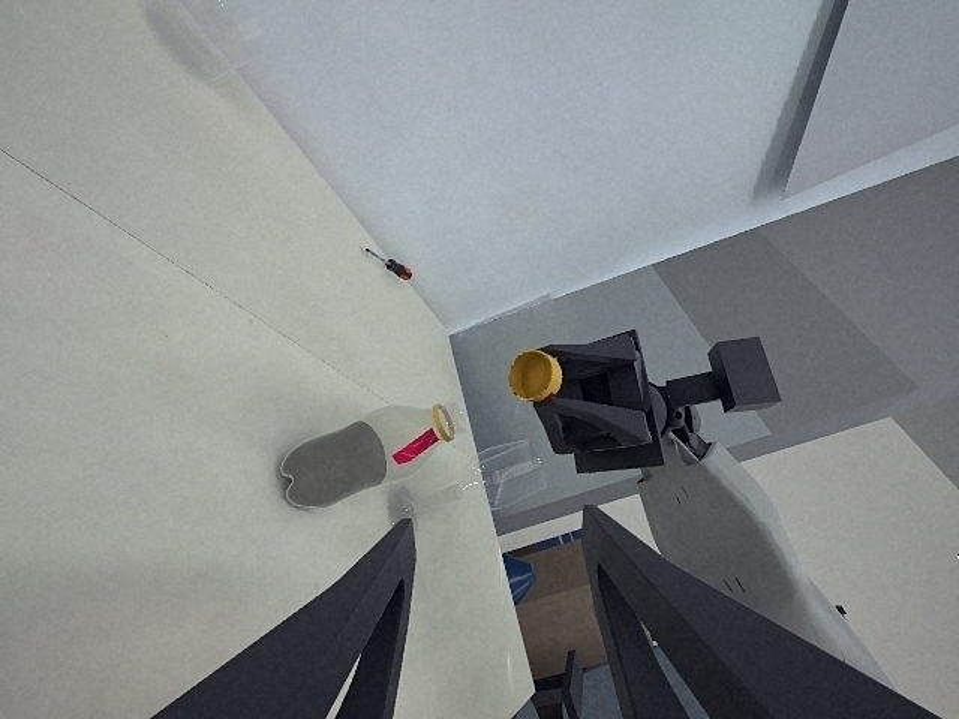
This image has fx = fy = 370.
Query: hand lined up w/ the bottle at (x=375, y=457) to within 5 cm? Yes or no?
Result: No
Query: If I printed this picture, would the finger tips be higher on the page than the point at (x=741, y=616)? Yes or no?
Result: Yes
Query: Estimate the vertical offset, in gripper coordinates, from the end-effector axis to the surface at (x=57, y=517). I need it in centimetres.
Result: 4.5 down
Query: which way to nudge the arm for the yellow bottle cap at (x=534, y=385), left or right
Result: right
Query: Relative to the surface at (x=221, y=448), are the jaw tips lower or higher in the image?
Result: Lower
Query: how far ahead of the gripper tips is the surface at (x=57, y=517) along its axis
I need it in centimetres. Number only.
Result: 5.4
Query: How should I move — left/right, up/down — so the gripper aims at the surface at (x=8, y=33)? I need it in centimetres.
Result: 30.8 left, 20.0 up
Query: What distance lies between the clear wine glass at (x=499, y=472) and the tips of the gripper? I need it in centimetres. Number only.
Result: 30.7
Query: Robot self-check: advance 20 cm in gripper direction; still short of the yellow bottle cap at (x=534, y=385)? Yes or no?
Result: No
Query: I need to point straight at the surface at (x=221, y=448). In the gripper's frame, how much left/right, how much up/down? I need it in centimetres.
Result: 18.9 left, 6.5 down
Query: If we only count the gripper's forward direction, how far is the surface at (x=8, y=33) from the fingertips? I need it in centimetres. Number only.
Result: 20.5
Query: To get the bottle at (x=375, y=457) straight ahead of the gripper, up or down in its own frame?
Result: down
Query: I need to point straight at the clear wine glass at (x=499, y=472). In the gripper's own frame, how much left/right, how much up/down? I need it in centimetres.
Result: 1.4 right, 16.5 down
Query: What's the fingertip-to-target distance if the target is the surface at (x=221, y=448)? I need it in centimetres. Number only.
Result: 24.6
